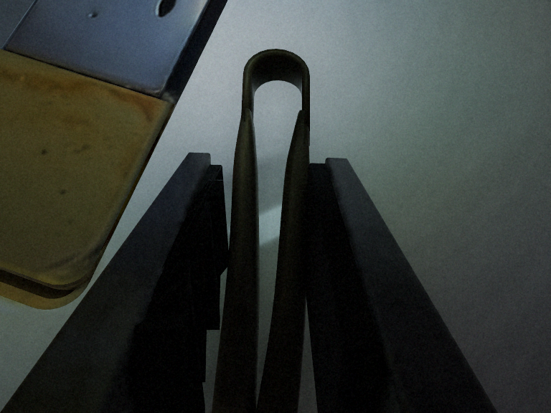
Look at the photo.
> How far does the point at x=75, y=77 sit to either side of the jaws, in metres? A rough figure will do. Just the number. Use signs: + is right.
-0.06
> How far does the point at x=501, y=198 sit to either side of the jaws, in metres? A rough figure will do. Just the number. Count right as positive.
+0.06
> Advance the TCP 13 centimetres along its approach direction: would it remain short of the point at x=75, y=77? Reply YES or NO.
NO
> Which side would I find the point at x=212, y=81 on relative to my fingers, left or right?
left
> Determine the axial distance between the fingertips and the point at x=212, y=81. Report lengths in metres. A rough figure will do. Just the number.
0.06
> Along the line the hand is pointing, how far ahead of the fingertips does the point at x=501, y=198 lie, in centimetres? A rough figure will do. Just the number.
4
